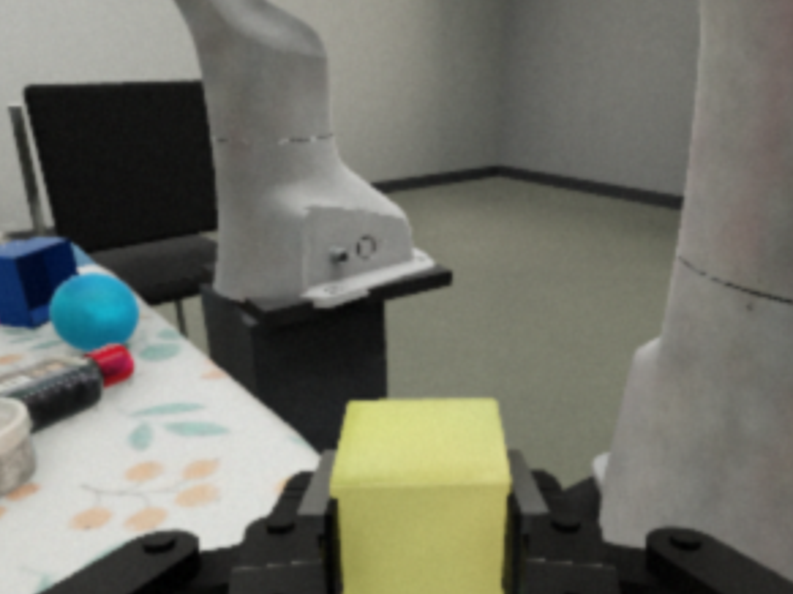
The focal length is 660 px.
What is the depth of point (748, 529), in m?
0.226
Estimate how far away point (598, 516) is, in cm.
31.7
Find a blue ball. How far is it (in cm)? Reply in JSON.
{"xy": [91, 295], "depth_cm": 49.1}
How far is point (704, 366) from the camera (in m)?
0.228
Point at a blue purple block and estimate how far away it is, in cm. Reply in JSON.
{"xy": [14, 298], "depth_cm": 55.9}
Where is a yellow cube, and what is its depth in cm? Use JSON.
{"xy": [407, 467], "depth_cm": 13.0}
